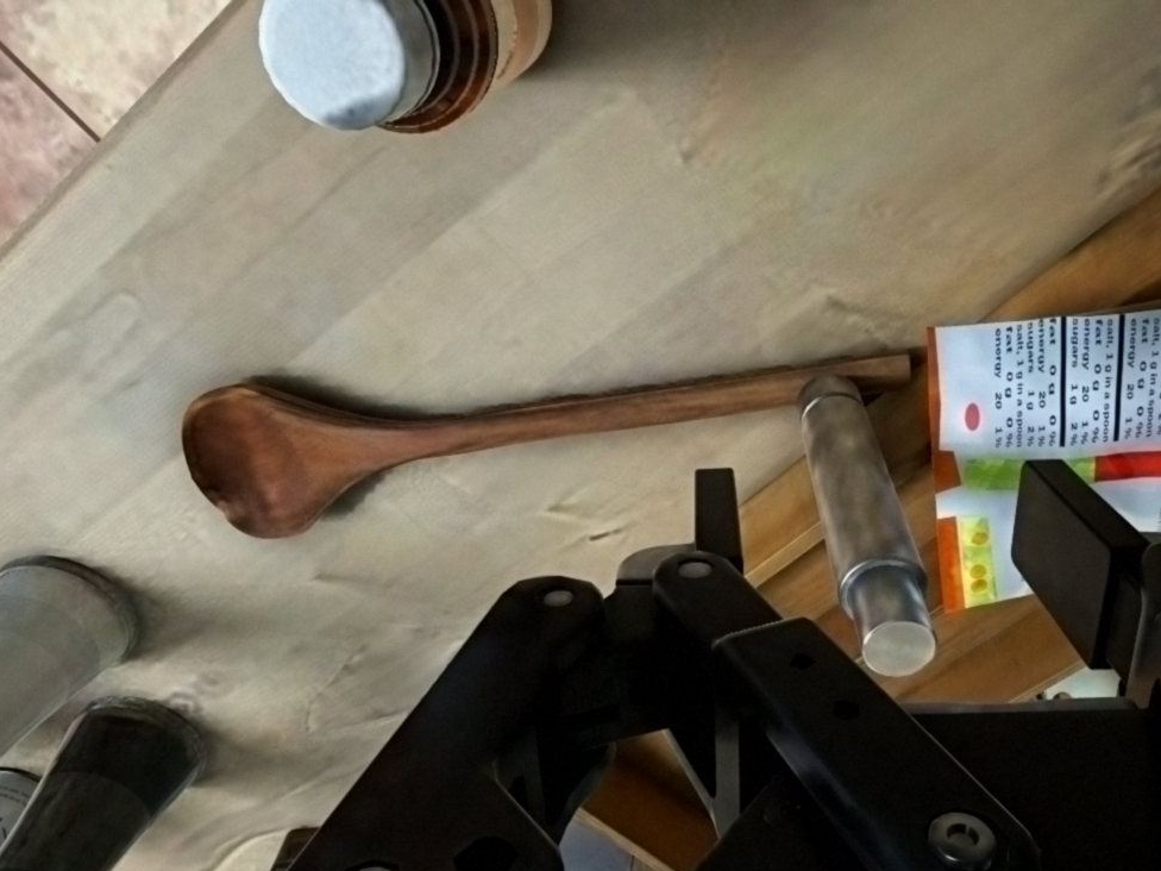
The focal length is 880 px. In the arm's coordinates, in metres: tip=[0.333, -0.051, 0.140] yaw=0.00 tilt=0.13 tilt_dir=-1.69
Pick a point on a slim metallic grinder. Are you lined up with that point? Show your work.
Slim metallic grinder: pixel (871, 557)
Where the gripper would land: (788, 243)
Error right in the picture ≈ 0.013 m
Error up in the picture ≈ -0.049 m
Picture right, in the arm's axes = (cos(yaw), sin(yaw)) = (cos(0.00), sin(0.00)) = (1.000, 0.000)
Picture up, in the arm's axes = (-sin(yaw), cos(yaw)) = (0.000, 1.000)
Move = error right × picture right + error up × picture up = 0.013 × (1.000, 0.000) + (-0.049) × (0.000, 1.000) = (0.013, -0.049) m
Target = tip + move = (0.333, -0.051) + (0.013, -0.049) = (0.346, -0.100) m
Length of the move = √(0.013² + (-0.049)²) = 0.051 m
Lined up (within 0.02 m)? 0.051 ≥ 0.02, so no
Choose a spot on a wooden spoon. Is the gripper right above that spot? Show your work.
Wooden spoon: pixel (287, 439)
Where the gripper would land: (788, 243)
Error right in the picture ≈ -0.204 m
Error up in the picture ≈ -0.075 m
Picture right, in the arm's axes = (cos(yaw), sin(yaw)) = (cos(0.00), sin(0.00)) = (1.000, 0.000)
Picture up, in the arm's axes = (-sin(yaw), cos(yaw)) = (0.000, 1.000)
Move = error right × picture right + error up × picture up = -0.204 × (1.000, 0.000) + (-0.075) × (0.000, 1.000) = (-0.204, -0.075) m
Target = tip + move = (0.333, -0.051) + (-0.204, -0.075) = (0.129, -0.126) m
Length of the move = √((-0.204)² + (-0.075)²) = 0.217 m
Lined up (within 0.02 m)? 0.217 ≥ 0.02, so no
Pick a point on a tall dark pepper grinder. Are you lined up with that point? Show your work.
Tall dark pepper grinder: pixel (130, 783)
Where the gripper would land: (788, 243)
Error right in the picture ≈ -0.308 m
Error up in the picture ≈ -0.240 m
Picture right, in the arm's axes = (cos(yaw), sin(yaw)) = (cos(0.00), sin(0.00)) = (1.000, 0.000)
Picture up, in the arm's axes = (-sin(yaw), cos(yaw)) = (0.000, 1.000)
Move = error right × picture right + error up × picture up = -0.308 × (1.000, 0.000) + (-0.240) × (0.000, 1.000) = (-0.308, -0.240) m
Target = tip + move = (0.333, -0.051) + (-0.308, -0.240) = (0.025, -0.291) m
Length of the move = √((-0.308)² + (-0.240)²) = 0.390 m
Lined up (within 0.02 m)? 0.390 ≥ 0.02, so no
